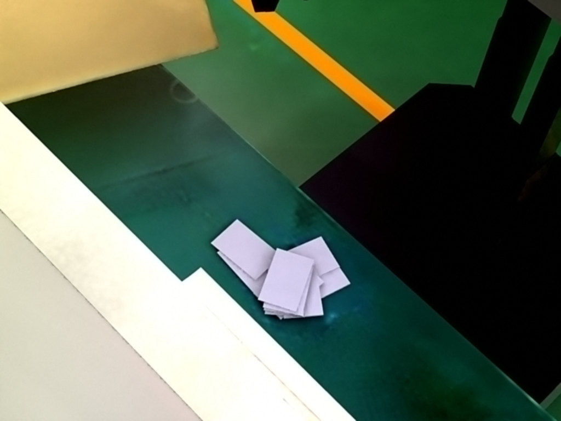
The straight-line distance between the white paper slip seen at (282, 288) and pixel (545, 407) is 0.89 meters.
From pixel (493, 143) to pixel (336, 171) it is 0.41 meters.
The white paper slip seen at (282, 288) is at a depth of 1.53 meters.
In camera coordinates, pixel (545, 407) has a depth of 2.20 meters.
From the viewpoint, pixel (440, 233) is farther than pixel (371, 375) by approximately 0.62 meters.
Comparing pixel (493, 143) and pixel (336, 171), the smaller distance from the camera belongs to pixel (493, 143).
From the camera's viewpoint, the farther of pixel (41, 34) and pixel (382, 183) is pixel (382, 183).
